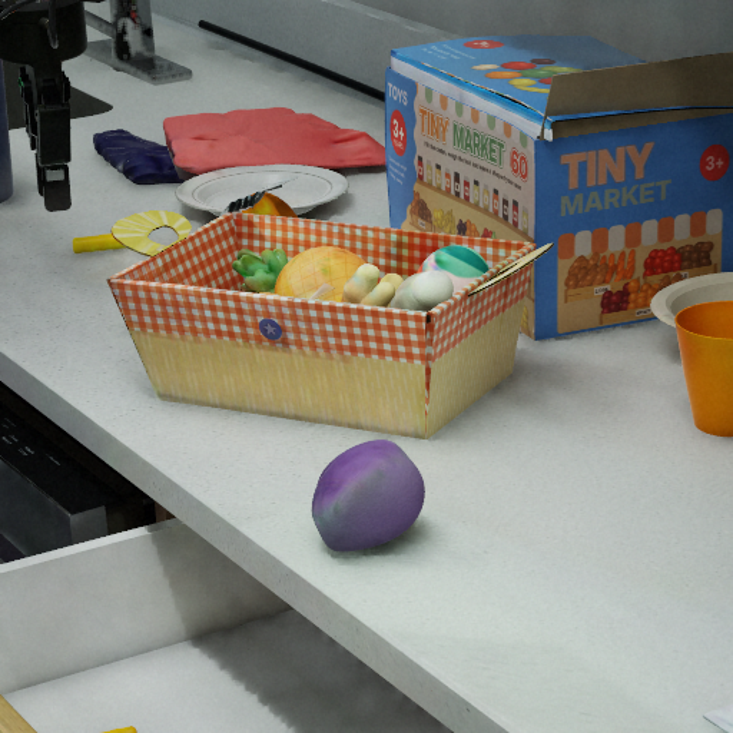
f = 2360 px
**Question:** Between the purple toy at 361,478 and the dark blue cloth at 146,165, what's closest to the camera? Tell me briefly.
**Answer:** The purple toy is closer to the camera.

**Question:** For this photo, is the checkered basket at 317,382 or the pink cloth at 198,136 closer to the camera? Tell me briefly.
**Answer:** It looks like the checkered basket is nearer.

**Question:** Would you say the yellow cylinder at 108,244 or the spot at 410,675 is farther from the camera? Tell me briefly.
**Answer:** The more distant is the yellow cylinder at 108,244.

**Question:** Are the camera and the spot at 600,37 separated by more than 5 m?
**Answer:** No.

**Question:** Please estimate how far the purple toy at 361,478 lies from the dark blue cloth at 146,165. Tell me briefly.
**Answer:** 0.91 m or so.

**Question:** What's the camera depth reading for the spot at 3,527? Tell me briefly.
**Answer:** Approximately 1.84 m.

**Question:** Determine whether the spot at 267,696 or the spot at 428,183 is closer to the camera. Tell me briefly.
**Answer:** Should be the spot at 267,696.

